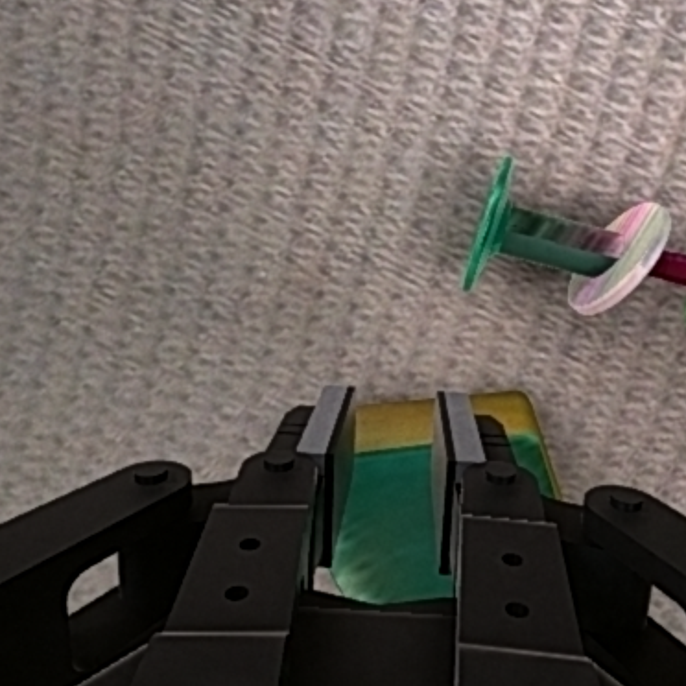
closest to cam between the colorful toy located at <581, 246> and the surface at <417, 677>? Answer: That's the surface at <417, 677>.
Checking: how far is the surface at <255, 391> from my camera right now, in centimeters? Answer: About 23.3 centimeters.
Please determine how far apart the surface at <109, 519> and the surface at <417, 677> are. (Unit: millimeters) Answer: Around 48 millimeters, point to point.
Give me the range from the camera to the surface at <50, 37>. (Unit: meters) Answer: About 0.208 meters from the camera.
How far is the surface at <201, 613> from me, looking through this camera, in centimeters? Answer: Roughly 7.3 centimeters.
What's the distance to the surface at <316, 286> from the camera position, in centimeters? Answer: Close to 22.1 centimeters.
